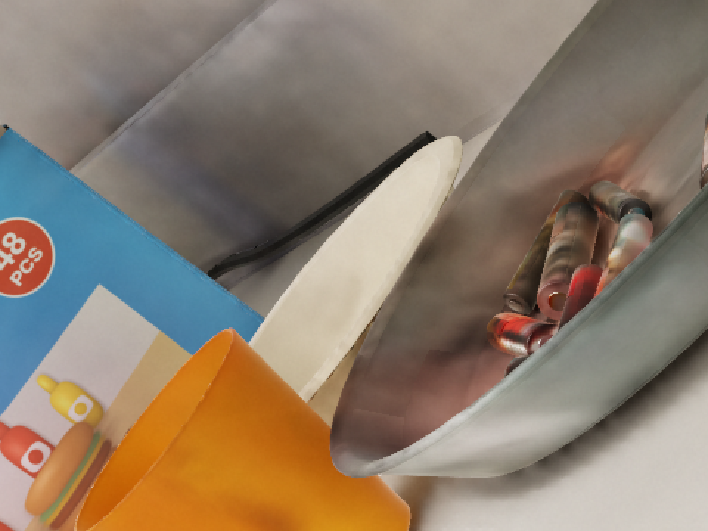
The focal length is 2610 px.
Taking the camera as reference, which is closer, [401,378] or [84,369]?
[401,378]

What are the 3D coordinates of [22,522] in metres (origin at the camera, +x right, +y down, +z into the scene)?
(-0.130, 0.101, 1.023)

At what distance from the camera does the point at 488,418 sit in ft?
2.277

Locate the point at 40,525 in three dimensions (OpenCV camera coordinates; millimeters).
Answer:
(-123, 102, 1025)

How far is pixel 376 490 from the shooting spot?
802mm

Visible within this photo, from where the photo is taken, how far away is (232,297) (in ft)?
3.408

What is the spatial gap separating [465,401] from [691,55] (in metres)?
0.141

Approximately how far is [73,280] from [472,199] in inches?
8.61

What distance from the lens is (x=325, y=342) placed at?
99.6cm

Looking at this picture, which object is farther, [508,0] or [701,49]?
[508,0]

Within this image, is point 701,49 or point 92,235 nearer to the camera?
point 701,49

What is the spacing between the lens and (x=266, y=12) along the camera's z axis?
3.667ft

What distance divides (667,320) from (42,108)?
72.0 cm

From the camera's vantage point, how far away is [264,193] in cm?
126.1

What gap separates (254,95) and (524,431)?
50.3 cm

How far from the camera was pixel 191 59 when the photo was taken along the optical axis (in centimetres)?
121.5

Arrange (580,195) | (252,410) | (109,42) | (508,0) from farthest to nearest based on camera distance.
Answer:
(109,42) > (508,0) > (580,195) > (252,410)

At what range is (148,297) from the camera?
1032 mm

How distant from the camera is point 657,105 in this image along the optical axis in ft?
2.820

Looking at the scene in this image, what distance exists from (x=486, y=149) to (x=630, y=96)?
5.1 centimetres

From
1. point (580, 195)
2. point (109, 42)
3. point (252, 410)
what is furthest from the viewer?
point (109, 42)

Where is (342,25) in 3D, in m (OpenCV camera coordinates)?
(-0.005, -0.100, 1.092)

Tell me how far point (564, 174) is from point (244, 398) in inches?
5.92
